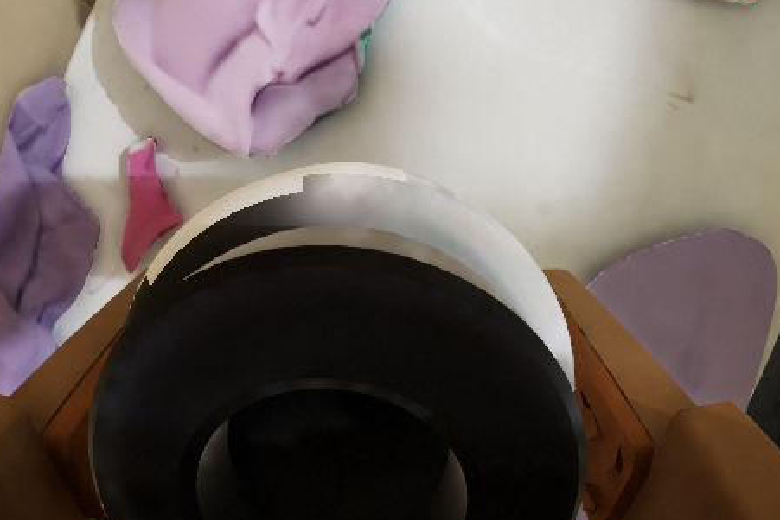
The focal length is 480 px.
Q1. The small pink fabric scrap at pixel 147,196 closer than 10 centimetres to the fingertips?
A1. Nope

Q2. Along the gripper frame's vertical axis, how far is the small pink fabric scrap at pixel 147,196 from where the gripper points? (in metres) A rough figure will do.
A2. 0.02 metres down

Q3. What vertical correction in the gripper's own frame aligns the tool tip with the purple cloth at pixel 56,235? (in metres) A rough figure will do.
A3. 0.04 metres down

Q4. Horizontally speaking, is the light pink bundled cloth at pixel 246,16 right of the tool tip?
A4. Nope

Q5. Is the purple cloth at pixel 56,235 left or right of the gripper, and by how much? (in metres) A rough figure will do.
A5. 0.16 metres to the left

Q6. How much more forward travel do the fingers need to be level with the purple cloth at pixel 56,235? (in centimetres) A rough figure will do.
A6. 14 centimetres

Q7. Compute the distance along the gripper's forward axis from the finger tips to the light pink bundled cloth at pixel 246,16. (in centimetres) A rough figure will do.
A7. 12 centimetres

